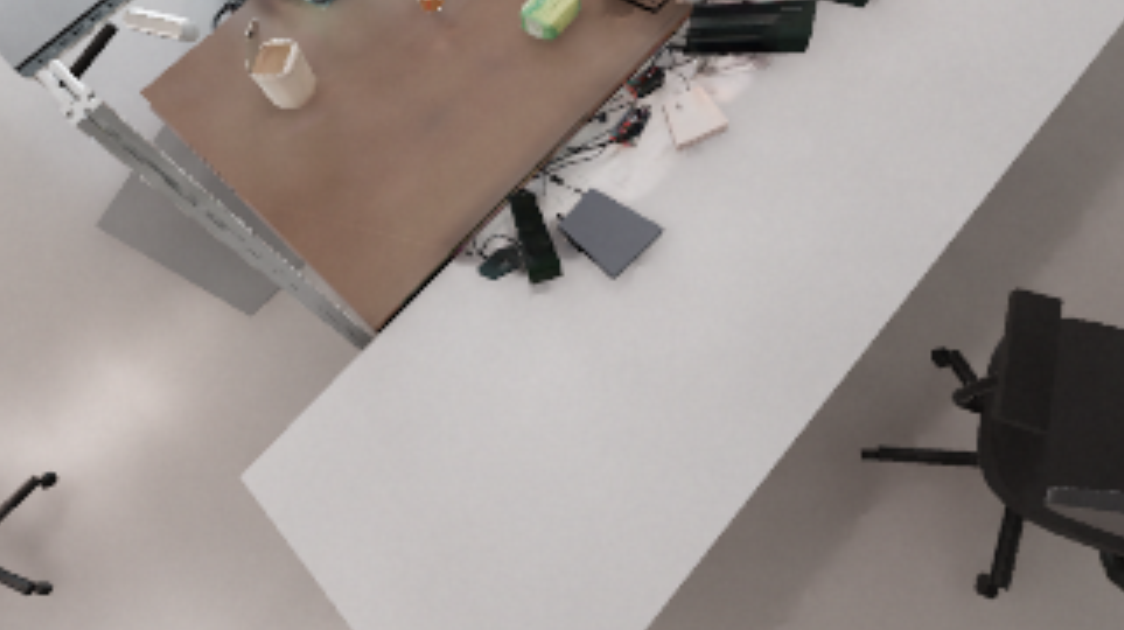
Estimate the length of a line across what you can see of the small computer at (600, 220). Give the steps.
Actual size: about 18.4 cm
Endpoints: (578, 199), (639, 255)
Size in pixels = sqrt((639 - 578)^2 + (255 - 199)^2) = 83 px
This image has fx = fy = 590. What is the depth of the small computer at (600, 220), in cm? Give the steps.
Distance from the camera = focal length * actual size / size in pixels = 590 * 18.4 / 83 = 130.8 cm
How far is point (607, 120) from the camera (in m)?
1.388
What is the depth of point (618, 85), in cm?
143.9
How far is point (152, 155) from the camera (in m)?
0.711
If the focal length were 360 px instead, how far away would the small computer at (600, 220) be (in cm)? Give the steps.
Distance from the camera = focal length * actual size / size in pixels = 360 * 18.4 / 83 = 79.8 cm
